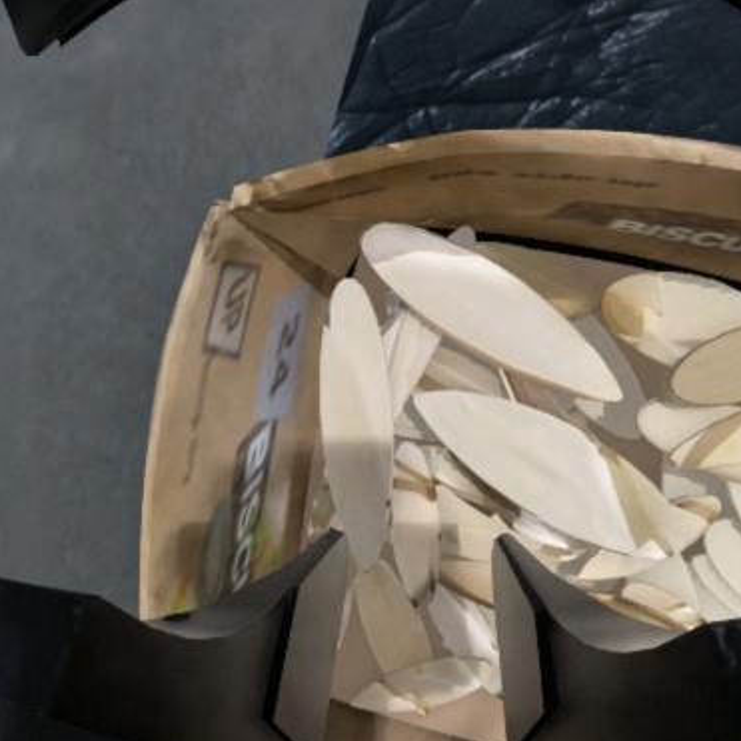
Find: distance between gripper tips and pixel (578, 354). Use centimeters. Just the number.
8.2

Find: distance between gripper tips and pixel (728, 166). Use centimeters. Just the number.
12.9

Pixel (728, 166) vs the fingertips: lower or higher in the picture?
higher

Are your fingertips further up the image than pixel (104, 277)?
no

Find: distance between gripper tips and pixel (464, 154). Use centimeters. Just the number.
10.5

